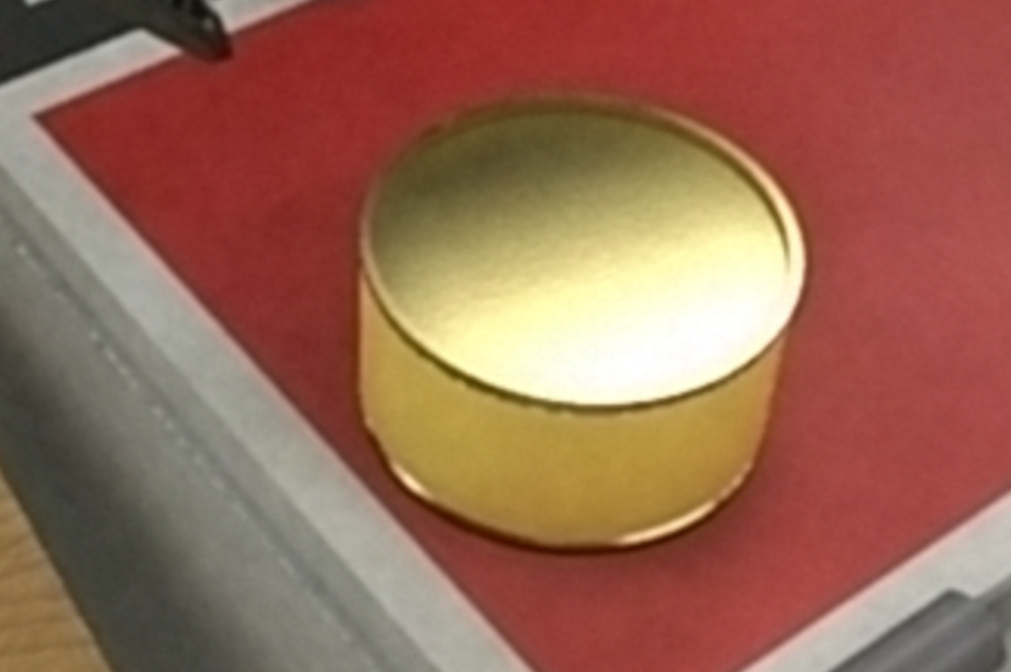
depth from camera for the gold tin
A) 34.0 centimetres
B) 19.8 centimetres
A

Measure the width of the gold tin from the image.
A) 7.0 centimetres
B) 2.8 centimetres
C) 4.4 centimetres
A

